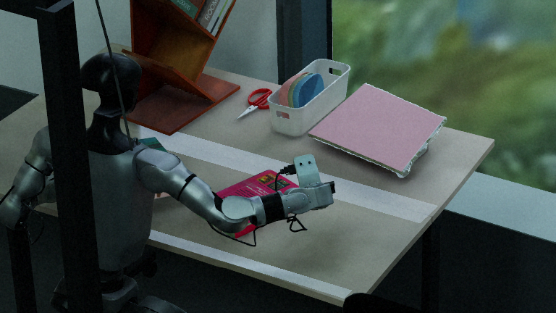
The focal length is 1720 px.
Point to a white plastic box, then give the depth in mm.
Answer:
(293, 124), 4373 mm

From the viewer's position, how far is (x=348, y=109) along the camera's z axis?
4383 millimetres

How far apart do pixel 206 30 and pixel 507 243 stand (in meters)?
1.037

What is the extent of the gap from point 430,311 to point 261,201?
91.6 centimetres

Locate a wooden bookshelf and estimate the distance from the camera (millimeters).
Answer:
(156, 30), 4516 millimeters

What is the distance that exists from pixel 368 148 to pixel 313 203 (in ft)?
1.895

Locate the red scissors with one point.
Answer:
(258, 103)

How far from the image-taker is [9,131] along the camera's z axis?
4464 millimetres

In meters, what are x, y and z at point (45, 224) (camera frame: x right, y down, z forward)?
(-0.740, 0.216, 5.479)

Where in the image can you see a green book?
(190,11)

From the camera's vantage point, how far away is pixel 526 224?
4.702 metres

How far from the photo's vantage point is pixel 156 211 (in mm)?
4110

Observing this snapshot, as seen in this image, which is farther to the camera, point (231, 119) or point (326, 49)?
point (326, 49)

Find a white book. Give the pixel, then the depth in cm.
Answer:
(228,5), 444.7 cm

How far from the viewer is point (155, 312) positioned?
3.867 meters

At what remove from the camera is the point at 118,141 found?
3.721 m

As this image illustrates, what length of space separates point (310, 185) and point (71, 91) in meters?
1.071

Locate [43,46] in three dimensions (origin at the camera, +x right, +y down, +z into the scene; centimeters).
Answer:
(-36.6, -17.1, 268.3)

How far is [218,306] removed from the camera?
16.622 ft

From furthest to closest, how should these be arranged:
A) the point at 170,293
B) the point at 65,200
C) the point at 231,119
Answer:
the point at 170,293 → the point at 231,119 → the point at 65,200

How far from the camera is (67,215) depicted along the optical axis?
2.833 m

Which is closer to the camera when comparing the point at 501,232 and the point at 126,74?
the point at 126,74
